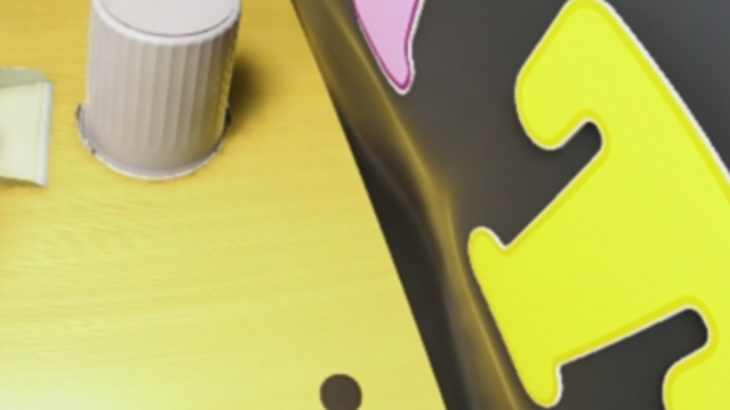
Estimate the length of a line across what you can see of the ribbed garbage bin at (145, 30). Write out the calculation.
True span ≈ 19.7 cm
Opposite edges: (88, 59), (231, 72)
Apparent span = sqrt((231 - 88)^2 + (72 - 59)^2) = 144 px
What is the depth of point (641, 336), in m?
0.287
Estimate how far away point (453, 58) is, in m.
0.456
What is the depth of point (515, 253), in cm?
41.1
